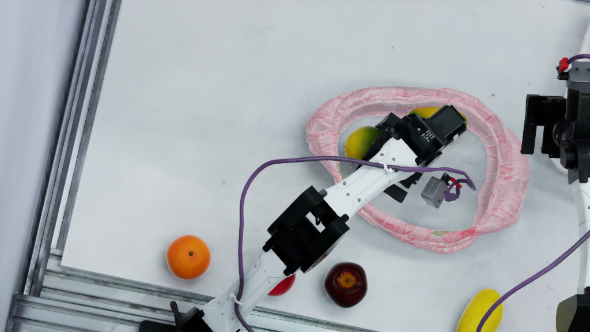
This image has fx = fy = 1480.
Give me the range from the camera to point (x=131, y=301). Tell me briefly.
Its depth is about 2.62 m.

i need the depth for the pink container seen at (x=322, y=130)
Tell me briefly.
The pink container seen at (x=322, y=130) sits about 2.68 m away.

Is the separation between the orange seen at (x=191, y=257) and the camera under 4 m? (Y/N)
Y

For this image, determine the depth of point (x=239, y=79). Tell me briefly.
Roughly 2.73 m from the viewpoint.

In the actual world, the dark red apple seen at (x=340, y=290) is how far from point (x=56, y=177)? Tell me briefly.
Just about 0.57 m.

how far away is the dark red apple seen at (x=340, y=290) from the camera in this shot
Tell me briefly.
It's 2.56 m away.

